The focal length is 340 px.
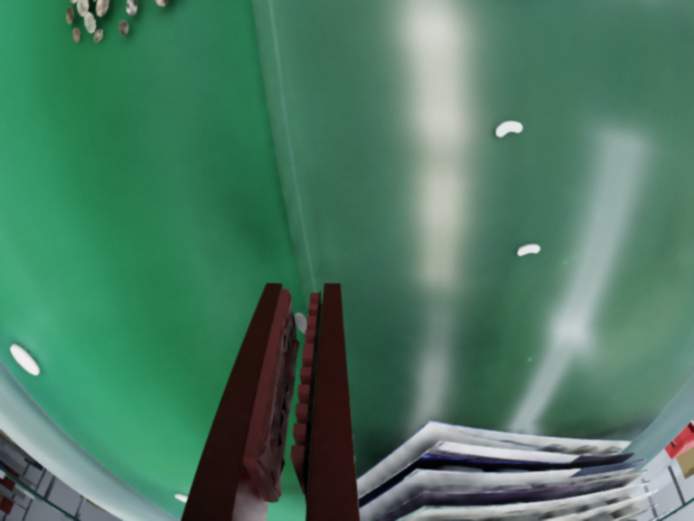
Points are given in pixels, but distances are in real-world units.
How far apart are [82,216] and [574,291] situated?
0.186 m

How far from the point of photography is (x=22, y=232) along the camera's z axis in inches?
4.15

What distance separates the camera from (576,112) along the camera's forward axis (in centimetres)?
7.3

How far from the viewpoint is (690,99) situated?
6.3cm

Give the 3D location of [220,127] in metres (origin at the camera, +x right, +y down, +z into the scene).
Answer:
(-0.035, -0.037, 0.084)

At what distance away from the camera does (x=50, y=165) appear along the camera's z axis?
0.089 meters

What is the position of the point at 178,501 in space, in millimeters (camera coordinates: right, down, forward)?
(-201, 287, 300)

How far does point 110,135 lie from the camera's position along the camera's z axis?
0.085 metres

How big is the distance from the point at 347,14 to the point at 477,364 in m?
0.129

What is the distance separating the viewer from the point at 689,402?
0.166 metres

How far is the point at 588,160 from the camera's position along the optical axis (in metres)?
0.080

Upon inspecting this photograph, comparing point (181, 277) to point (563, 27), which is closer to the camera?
point (563, 27)

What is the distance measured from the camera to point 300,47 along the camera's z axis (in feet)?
0.231

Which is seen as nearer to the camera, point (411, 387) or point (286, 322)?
point (286, 322)

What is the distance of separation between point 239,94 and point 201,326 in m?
0.089

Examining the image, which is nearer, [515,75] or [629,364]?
[515,75]

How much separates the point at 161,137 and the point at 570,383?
0.199 meters
